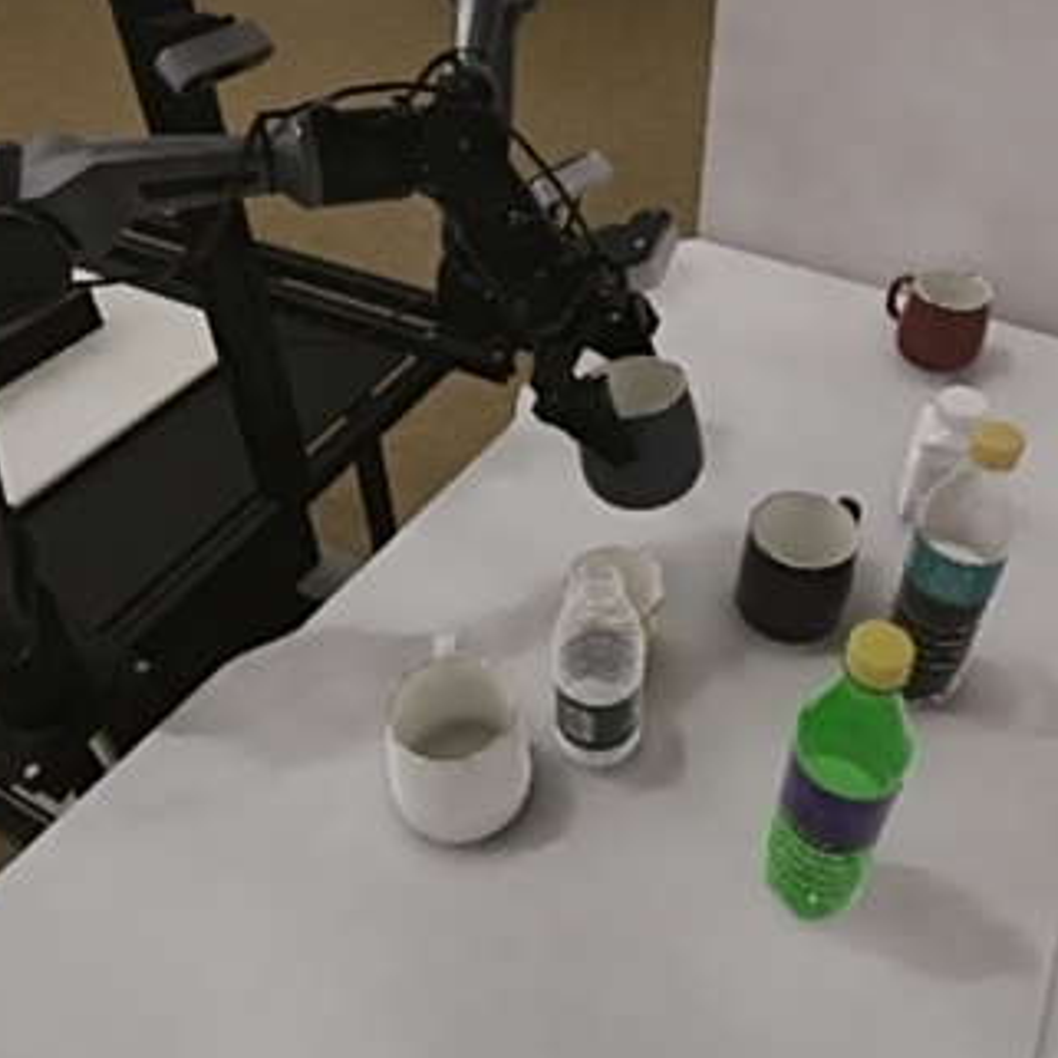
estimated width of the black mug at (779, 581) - 8.7 cm
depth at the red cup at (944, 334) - 98.8 cm
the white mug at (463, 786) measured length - 13.3 cm
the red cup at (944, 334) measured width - 9.1 cm
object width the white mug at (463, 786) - 8.4 cm
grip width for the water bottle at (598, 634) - 5.7 cm
